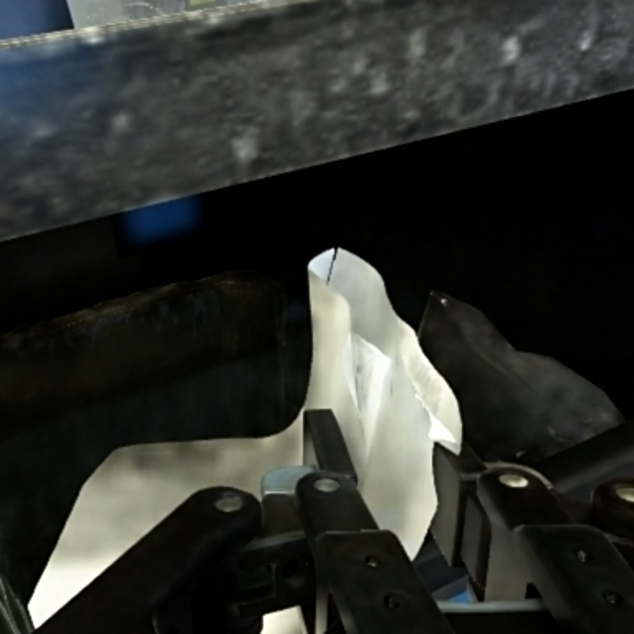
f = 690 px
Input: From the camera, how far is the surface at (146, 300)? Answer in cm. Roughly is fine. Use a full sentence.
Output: From the viewpoint of this photo, the surface at (146, 300) is 59cm away.
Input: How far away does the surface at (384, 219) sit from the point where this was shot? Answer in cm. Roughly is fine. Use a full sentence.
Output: The surface at (384, 219) is at a depth of 55cm.
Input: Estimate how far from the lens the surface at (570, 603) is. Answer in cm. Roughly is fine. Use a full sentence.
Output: By my estimate, the surface at (570, 603) is 9cm from the camera.
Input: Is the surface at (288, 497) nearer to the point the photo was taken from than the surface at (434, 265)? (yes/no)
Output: Yes
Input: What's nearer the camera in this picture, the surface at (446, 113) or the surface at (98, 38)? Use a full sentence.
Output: Between the surface at (446, 113) and the surface at (98, 38), the lens is nearest to the surface at (98, 38).
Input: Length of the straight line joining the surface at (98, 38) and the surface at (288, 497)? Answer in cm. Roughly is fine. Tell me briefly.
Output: Straight-line distance, the surface at (98, 38) to the surface at (288, 497): 9cm.
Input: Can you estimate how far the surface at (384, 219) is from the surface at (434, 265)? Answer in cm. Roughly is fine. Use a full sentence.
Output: The surface at (434, 265) and the surface at (384, 219) are 6cm apart.
